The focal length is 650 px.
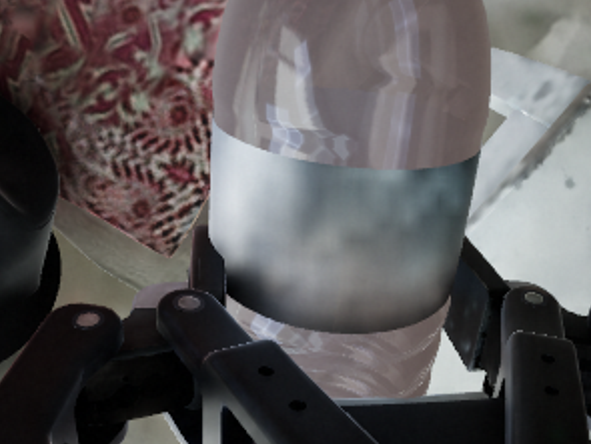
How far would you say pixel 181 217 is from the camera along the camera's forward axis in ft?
1.435

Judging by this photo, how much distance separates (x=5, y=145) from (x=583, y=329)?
0.347 metres

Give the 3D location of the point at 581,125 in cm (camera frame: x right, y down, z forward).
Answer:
(12.7, -4.3, 26.7)

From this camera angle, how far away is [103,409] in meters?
0.113

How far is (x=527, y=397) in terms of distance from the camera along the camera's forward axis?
9.1 centimetres

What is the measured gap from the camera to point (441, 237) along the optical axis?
0.133 metres

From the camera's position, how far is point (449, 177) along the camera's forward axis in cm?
12.6

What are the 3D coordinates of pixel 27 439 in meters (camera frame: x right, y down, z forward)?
(-0.036, 0.030, 0.080)

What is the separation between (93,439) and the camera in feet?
0.370

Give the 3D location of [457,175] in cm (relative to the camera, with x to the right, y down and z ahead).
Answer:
(3.3, -0.9, 12.8)

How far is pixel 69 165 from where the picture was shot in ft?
1.354

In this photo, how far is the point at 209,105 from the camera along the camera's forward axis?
0.401 m

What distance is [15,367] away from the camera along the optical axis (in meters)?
0.095

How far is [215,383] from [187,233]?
355 mm
